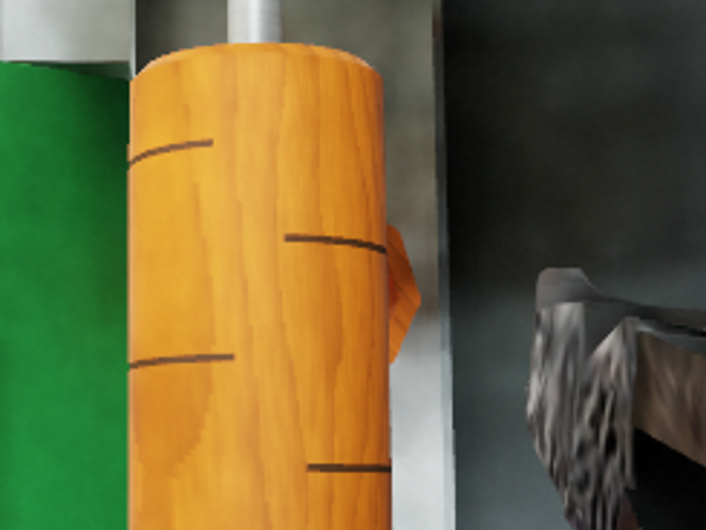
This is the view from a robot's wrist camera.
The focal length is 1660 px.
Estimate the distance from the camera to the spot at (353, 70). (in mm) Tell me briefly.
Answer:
Around 174 mm.
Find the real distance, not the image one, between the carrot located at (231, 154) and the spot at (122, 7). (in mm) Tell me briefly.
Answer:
About 93 mm.
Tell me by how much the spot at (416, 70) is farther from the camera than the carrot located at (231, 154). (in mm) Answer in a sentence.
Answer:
Depth difference is 113 mm.
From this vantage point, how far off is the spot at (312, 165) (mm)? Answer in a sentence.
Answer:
It's 169 mm away.
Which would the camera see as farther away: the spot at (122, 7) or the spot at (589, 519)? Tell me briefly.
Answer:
The spot at (122, 7).
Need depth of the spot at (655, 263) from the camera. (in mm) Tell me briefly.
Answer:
Looks like 298 mm.
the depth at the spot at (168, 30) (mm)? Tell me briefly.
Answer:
About 278 mm.
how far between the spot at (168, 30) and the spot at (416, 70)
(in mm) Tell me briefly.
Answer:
Around 42 mm.
